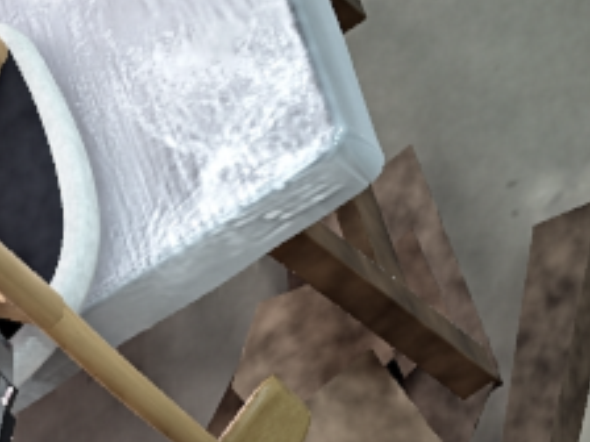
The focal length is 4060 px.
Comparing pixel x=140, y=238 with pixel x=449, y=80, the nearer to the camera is pixel x=140, y=238.
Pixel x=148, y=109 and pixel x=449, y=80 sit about 0.87 m from each other.
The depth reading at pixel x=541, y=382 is 4.70 m.
